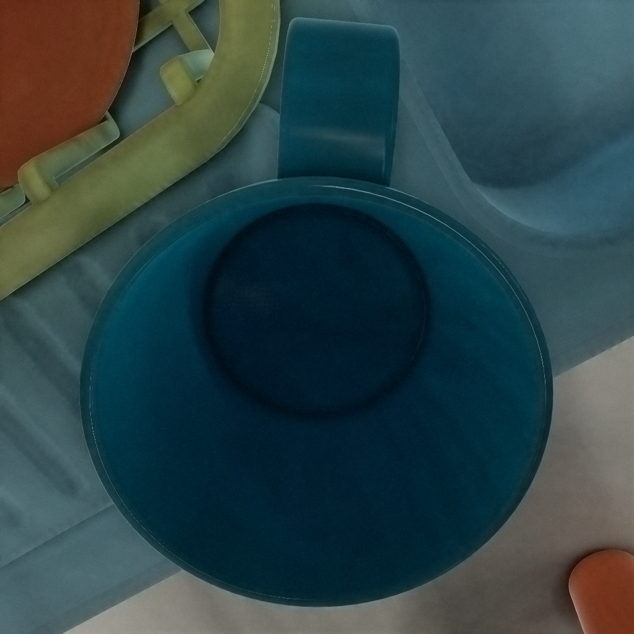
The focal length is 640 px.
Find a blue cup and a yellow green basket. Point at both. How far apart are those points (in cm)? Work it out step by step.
Blue cup: pixel (347, 429), depth ≈ 11.9 cm
Yellow green basket: pixel (145, 174), depth ≈ 10.6 cm
Gap across the image ≈ 5.6 cm
Depth gap = 11.9 - 10.6 = 1.3 cm
Total distance = √(gap across the image² + depth gap²) = √(5.6² + 1.3²) = 5.7 cm
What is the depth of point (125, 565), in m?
0.140
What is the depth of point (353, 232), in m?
0.112
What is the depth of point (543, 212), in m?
0.136
